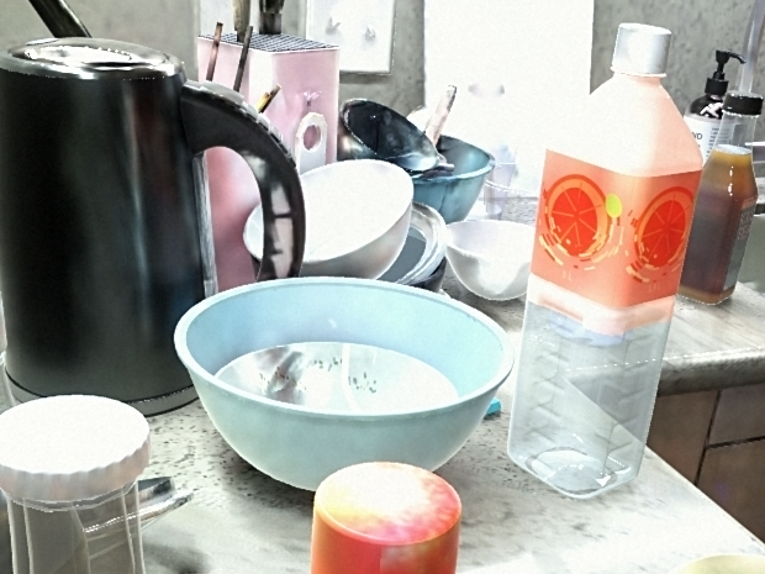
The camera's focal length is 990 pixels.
What is the real-world size of the clear plastic bottle at (576,327) at its longest in centimetres? Return JSON. Answer: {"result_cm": 27.5}
Grasp planning: width of the clear plastic bottle at (576,327) in centimetres? Return JSON. Answer: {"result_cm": 9.7}
Which of these two is further from the camera: the clear plastic bottle at (576,327), the black handle at (58,8)? Return JSON. Answer: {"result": "black handle"}
